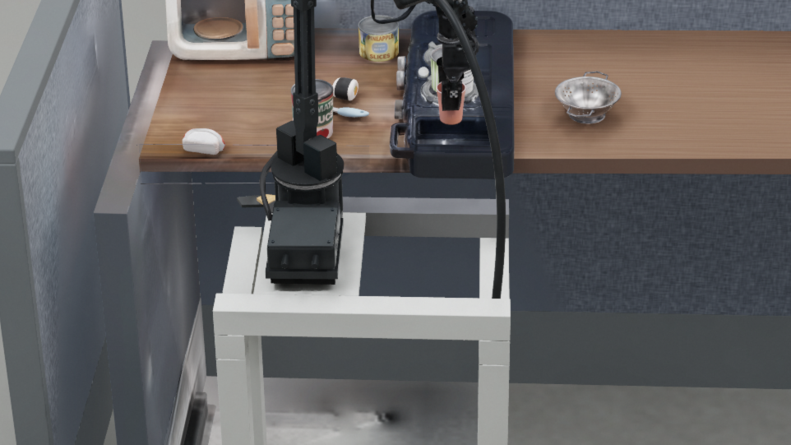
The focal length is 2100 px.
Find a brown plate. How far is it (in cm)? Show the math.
Position in the image: (217, 29)
Edge pixels: (193, 29), (242, 29)
Apparent size = 242 - 193 = 49 px
True size ≈ 7.9 cm
Distance from the camera = focal length · true size / apparent size = 2100 · 7.9 / 49 = 338.6 cm
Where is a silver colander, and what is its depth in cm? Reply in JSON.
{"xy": [580, 99], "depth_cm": 317.7}
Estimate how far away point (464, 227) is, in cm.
295.2
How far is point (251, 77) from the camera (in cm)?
330.1
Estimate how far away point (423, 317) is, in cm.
274.4
